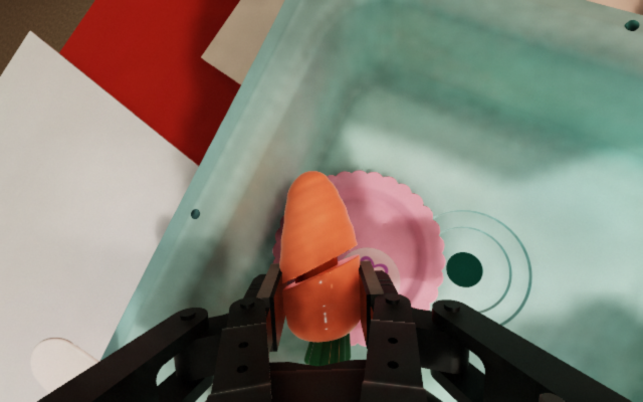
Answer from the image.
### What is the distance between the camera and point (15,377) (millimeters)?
Depth: 275 mm.

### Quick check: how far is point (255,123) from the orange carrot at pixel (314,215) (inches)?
The distance is about 1.8 in.

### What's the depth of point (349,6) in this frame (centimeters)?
13.4 cm from the camera.

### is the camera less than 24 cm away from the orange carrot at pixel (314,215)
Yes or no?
Yes

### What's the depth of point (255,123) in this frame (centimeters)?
It's roughly 13.3 cm from the lens.

